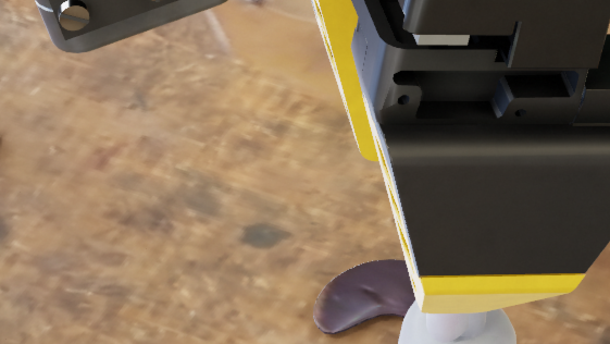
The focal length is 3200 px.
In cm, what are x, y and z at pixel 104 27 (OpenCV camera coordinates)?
(-4.1, -2.9, 65.0)

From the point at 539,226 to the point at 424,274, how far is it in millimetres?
25

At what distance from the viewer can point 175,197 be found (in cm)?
84.6

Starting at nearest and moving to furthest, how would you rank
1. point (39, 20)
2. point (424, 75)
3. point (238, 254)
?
point (424, 75) → point (238, 254) → point (39, 20)

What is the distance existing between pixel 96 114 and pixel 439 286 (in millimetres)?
232

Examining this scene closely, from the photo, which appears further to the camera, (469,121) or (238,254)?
(238,254)

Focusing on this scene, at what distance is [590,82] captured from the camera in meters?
0.643

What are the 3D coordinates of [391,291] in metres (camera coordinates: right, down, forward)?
(0.022, 0.030, 0.815)

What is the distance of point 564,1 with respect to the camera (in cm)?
62.1

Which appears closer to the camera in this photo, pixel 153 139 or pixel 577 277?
pixel 577 277

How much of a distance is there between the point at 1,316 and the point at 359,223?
97 millimetres

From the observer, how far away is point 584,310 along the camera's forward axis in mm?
811

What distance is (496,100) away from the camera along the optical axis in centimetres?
64.5

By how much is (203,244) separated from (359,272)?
4.3 centimetres

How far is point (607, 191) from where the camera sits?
652 millimetres

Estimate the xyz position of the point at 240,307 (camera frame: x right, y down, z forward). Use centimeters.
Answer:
(-1.6, 3.4, 81.6)

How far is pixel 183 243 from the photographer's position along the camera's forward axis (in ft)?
2.735

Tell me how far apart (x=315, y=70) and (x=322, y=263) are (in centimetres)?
7.6

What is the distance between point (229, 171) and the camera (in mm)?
853

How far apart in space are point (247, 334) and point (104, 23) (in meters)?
0.189

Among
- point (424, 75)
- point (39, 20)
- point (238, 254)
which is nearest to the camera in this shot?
point (424, 75)

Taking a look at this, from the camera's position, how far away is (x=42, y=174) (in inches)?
33.64

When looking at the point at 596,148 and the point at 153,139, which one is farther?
the point at 153,139
